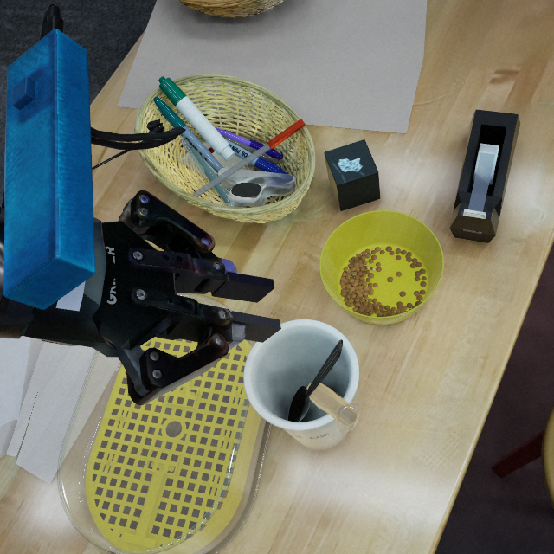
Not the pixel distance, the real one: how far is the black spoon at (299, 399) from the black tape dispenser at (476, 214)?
9.5 in

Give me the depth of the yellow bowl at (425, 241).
27.1 in

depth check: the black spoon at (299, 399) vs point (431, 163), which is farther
point (431, 163)

